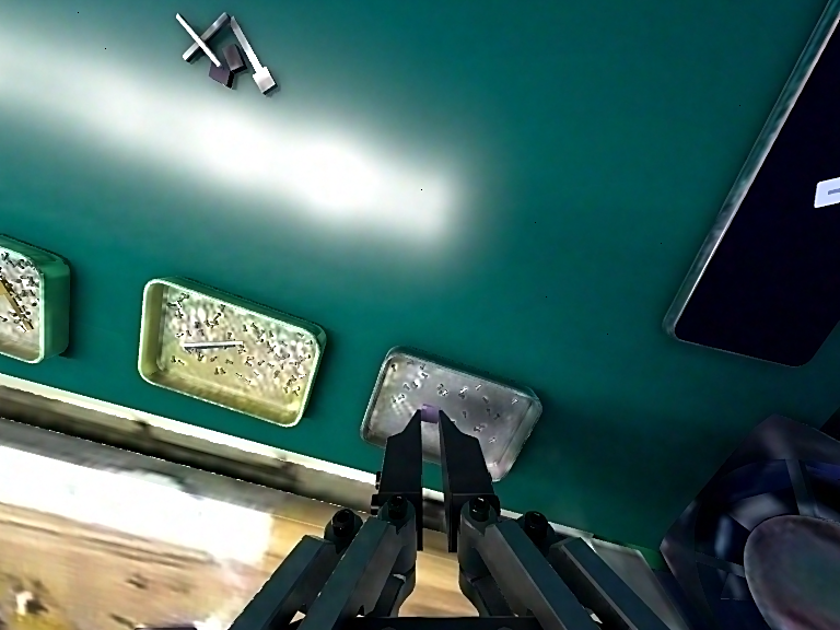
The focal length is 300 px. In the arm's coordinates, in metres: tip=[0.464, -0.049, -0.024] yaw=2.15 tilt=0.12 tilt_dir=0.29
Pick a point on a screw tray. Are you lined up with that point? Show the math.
Screw tray: pixel (25, 266)
Spot straight below the gripper: (429, 386)
Error right in the picture ≈ -0.208 m
Error up in the picture ≈ 0.067 m
Picture right, in the arm's axes = (cos(yaw), sin(yaw)) = (cos(2.15), sin(2.15)) = (-0.547, 0.837)
Picture up, in the arm's axes = (-sin(yaw), cos(yaw)) = (-0.837, -0.547)
Move = error right × picture right + error up × picture up = -0.208 × (-0.547, 0.837) + 0.067 × (-0.837, -0.547) = (0.058, -0.211) m
Goal = tip + move = (0.464, -0.049) + (0.058, -0.211) = (0.522, -0.260) m
Distance to move = √(0.058² + (-0.211)²) = 0.219 m
Lined up (within 0.02 m)? 0.219 ≥ 0.02, so no
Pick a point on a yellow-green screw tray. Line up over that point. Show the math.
Yellow-green screw tray: pixel (264, 364)
Spot straight below the gripper: (429, 386)
Error right in the picture ≈ -0.093 m
Error up in the picture ≈ 0.012 m
Picture right, in the arm's axes = (cos(yaw), sin(yaw)) = (cos(2.15), sin(2.15)) = (-0.547, 0.837)
Picture up, in the arm's axes = (-sin(yaw), cos(yaw)) = (-0.837, -0.547)
Move = error right × picture right + error up × picture up = -0.093 × (-0.547, 0.837) + 0.012 × (-0.837, -0.547) = (0.041, -0.084) m
Goal = tip + move = (0.464, -0.049) + (0.041, -0.084) = (0.505, -0.133) m
Distance to move = √(0.041² + (-0.084)²) = 0.093 m
Already lined up (within 0.02 m)? 0.093 ≥ 0.02, so no
